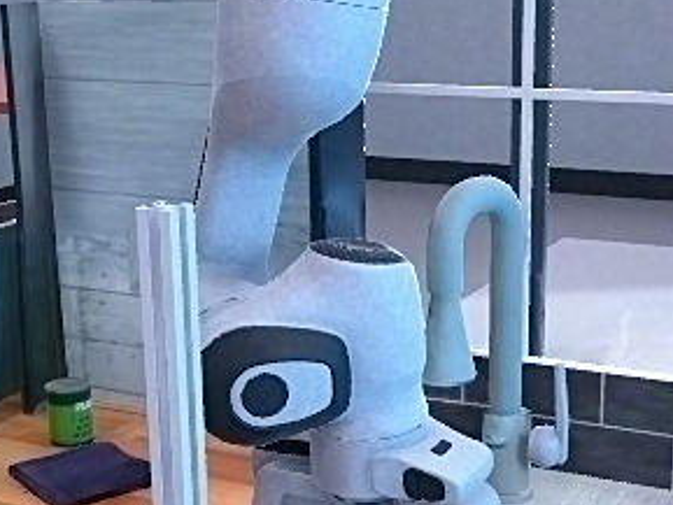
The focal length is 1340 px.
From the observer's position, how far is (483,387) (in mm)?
1179

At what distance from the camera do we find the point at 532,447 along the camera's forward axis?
107.8cm

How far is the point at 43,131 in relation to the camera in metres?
1.308

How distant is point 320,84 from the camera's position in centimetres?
84.9

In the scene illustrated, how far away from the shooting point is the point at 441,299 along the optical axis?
100.4cm

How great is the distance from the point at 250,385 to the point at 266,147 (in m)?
0.174

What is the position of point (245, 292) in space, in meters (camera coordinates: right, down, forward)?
(-0.065, 0.028, 0.954)

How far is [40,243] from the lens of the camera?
4.309 ft

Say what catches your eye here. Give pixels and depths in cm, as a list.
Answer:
- tap lever (546,447): 107.2 cm
- tap spout (508,282): 106.1 cm
- dark purple cloth (66,492): 111.6 cm
- can (66,392): 122.5 cm

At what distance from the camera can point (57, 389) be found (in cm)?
123.3

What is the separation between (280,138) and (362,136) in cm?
26.8

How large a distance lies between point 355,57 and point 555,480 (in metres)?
0.465

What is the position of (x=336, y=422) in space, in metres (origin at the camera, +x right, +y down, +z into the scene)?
(0.000, 0.119, 0.932)

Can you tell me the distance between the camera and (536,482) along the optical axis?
1.136m
